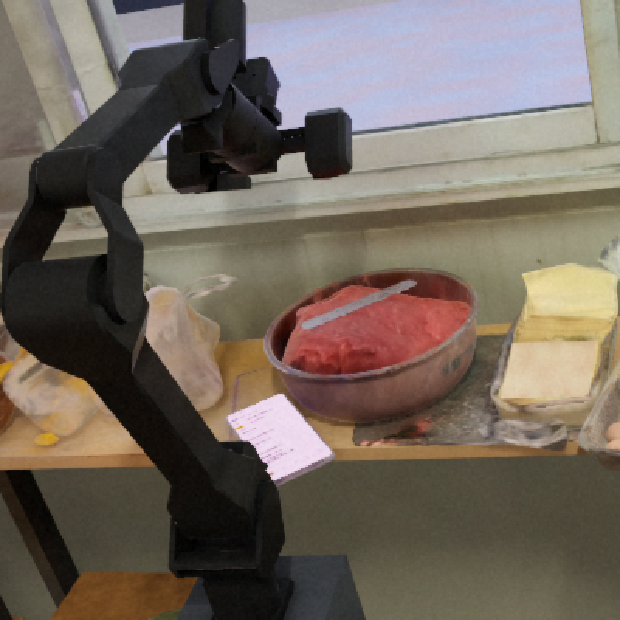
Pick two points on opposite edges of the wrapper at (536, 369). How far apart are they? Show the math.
True size ≈ 9.0 cm
Endpoints: (506, 370), (593, 368)
Apparent size = √((593 − 506)² + (370 − 368)²) = 87 px
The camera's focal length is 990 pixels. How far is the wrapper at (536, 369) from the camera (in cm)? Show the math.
Distance from the camera = focal length × true size / apparent size = 990 × 9.0 / 87 = 102.4 cm
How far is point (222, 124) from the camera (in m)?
0.85
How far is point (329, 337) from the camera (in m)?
1.06
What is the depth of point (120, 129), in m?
0.69
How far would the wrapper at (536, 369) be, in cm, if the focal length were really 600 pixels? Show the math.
Distance from the camera = focal length × true size / apparent size = 600 × 9.0 / 87 = 62.1 cm
